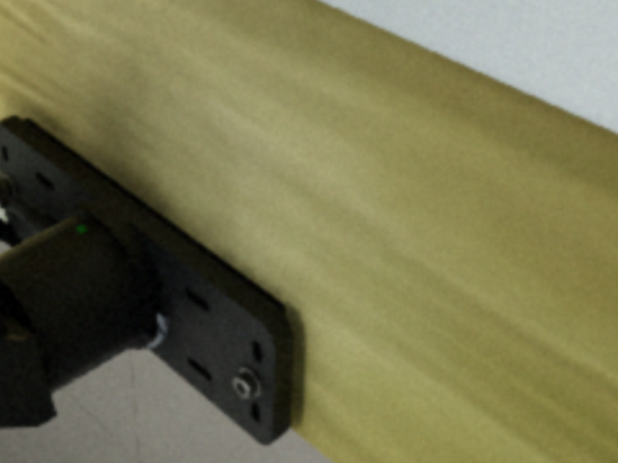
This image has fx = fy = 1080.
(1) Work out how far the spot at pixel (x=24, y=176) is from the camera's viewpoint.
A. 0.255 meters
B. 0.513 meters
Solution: B. 0.513 meters
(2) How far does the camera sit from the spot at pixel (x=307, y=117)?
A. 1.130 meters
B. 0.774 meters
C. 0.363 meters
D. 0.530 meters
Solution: C. 0.363 meters
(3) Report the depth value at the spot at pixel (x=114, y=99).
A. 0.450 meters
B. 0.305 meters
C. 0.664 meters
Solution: A. 0.450 meters
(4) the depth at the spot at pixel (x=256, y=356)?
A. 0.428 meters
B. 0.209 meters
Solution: A. 0.428 meters
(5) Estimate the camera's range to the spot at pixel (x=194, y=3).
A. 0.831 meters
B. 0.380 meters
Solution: B. 0.380 meters
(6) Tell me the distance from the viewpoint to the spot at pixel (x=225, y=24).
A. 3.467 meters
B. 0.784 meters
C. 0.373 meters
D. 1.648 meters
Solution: C. 0.373 meters
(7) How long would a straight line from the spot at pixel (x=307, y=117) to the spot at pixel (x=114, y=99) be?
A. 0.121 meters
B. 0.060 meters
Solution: A. 0.121 meters
